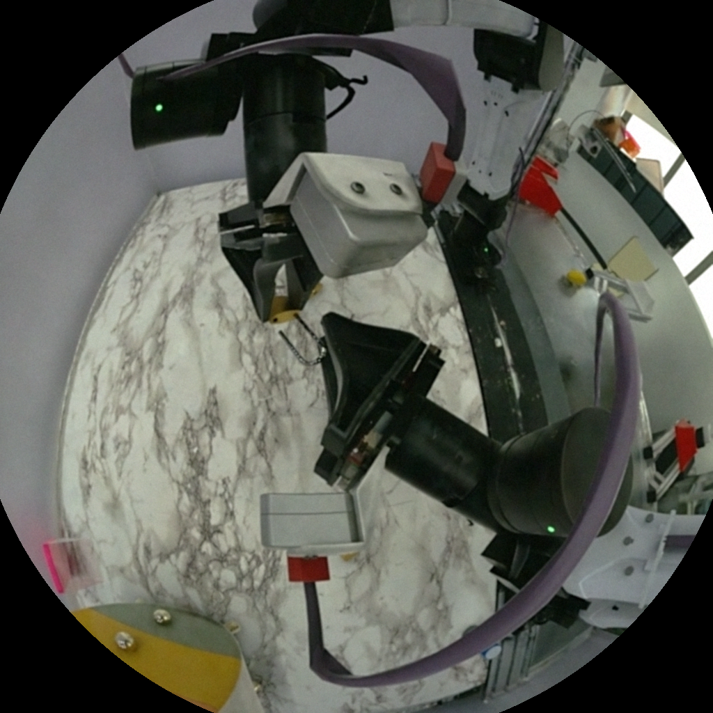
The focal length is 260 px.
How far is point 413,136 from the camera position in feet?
1.633

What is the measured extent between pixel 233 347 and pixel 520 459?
0.358 meters

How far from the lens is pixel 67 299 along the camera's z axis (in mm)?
282

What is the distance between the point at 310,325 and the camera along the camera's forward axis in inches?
14.77

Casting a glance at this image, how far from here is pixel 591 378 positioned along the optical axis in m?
0.398

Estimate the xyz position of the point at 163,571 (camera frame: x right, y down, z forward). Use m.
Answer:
(-0.259, 0.289, 0.203)

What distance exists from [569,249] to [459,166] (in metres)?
0.848

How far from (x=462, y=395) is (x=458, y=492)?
0.786 feet

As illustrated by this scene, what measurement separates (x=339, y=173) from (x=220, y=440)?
323 millimetres

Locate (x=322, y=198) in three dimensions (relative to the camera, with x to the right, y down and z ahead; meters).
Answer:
(-0.012, -0.053, 0.078)

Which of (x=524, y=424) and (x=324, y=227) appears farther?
(x=524, y=424)

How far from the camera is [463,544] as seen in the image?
0.880 ft

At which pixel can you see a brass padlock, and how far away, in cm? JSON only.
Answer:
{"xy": [287, 310], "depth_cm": 22.8}

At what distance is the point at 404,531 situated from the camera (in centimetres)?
27.3

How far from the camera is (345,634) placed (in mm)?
202

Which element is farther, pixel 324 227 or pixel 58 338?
pixel 58 338

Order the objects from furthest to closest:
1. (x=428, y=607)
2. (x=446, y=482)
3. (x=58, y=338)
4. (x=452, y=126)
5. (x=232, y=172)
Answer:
1. (x=232, y=172)
2. (x=58, y=338)
3. (x=428, y=607)
4. (x=446, y=482)
5. (x=452, y=126)

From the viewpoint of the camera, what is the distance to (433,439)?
0.143 m
